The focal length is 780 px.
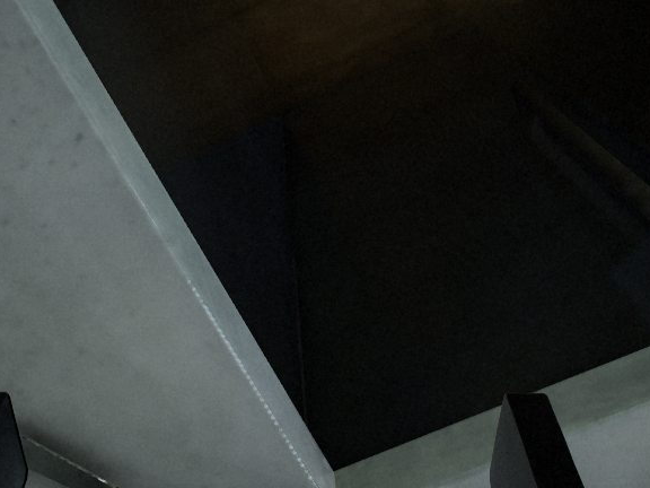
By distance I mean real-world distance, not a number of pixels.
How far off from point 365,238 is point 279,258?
0.078 meters

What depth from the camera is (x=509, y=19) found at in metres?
1.001

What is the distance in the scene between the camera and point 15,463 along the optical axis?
13.6 centimetres

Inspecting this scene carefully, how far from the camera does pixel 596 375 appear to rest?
397 mm

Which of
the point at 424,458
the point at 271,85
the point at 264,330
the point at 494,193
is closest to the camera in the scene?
the point at 424,458

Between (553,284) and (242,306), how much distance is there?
19.8 centimetres

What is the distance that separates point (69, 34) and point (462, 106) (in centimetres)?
57.3

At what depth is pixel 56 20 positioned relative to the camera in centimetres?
29.8

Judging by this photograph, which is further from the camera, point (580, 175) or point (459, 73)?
point (459, 73)

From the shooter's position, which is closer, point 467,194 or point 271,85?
point 467,194

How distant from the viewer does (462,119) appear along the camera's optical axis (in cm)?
79.2

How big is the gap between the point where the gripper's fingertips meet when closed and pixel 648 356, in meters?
0.301

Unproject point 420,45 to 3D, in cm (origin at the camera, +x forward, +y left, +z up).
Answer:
(120.0, -14.7, 30.5)

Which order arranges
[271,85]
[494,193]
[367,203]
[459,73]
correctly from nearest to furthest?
1. [494,193]
2. [367,203]
3. [459,73]
4. [271,85]

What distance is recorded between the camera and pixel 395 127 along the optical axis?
0.857 meters

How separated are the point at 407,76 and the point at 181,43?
0.431m

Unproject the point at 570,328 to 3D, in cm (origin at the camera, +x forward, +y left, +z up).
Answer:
(45.5, -14.2, -4.9)

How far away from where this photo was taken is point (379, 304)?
566 millimetres

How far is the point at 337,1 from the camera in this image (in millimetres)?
1162

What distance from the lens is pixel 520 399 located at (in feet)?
0.429

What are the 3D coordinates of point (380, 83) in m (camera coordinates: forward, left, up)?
(1.017, -0.073, 0.210)

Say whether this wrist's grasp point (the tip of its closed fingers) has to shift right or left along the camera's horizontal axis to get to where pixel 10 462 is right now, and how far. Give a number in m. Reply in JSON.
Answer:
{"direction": "left", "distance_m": 0.042}

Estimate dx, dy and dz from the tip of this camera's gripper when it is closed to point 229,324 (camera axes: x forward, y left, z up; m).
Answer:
(0.199, 0.030, -0.009)

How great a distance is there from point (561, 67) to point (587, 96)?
0.098 metres

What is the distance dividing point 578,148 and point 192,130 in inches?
10.93

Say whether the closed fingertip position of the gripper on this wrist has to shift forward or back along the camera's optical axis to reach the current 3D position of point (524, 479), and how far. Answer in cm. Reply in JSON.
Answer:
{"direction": "back", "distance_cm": 2.8}

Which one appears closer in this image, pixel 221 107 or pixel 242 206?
pixel 242 206
